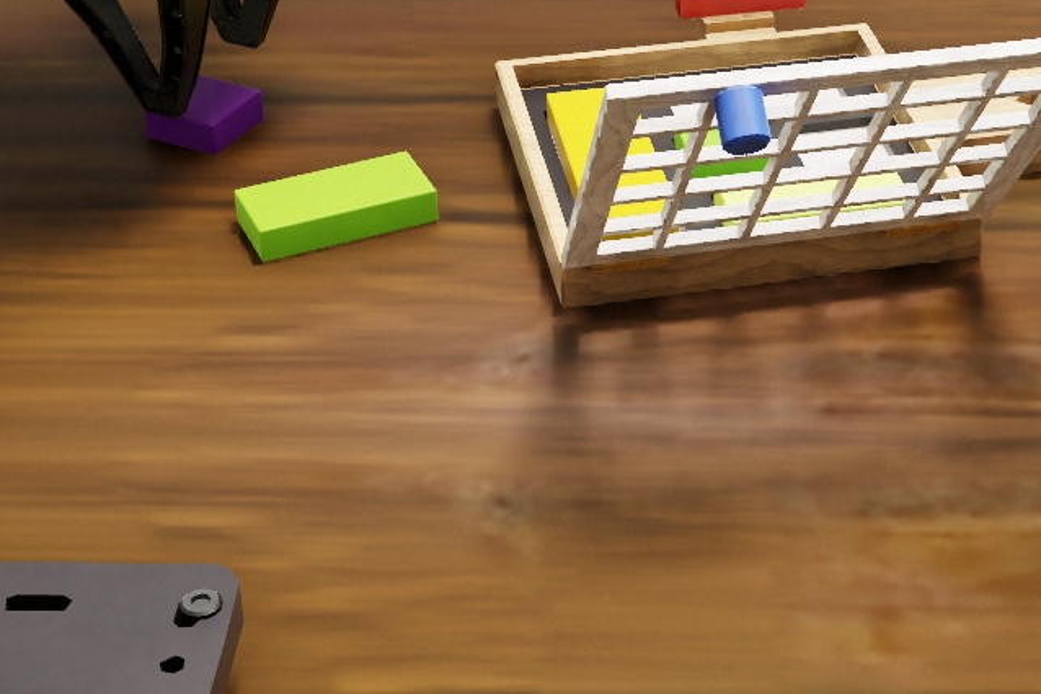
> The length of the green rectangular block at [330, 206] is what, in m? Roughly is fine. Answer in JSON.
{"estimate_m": 0.06}
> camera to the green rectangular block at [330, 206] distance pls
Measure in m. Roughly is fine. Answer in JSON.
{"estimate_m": 0.73}
